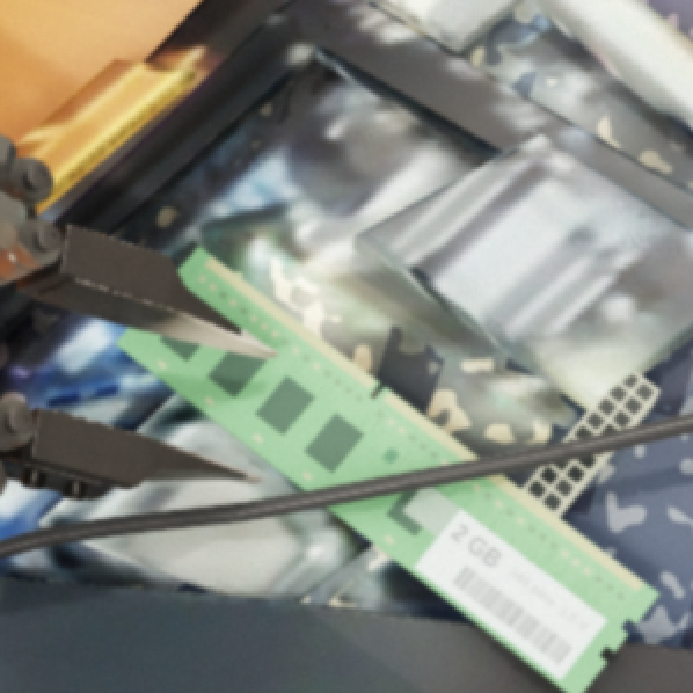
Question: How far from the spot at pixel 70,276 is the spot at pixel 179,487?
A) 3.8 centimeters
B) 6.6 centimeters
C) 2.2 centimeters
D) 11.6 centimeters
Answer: B

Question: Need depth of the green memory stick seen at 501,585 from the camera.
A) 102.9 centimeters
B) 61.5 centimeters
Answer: B

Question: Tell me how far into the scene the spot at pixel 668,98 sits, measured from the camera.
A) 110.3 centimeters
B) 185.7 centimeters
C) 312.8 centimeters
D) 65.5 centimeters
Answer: D

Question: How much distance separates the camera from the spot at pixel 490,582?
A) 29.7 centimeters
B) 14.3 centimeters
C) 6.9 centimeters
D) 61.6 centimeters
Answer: D

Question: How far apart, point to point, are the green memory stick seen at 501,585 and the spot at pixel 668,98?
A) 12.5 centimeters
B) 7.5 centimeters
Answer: A

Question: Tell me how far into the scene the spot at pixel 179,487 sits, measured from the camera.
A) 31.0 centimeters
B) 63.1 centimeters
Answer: B

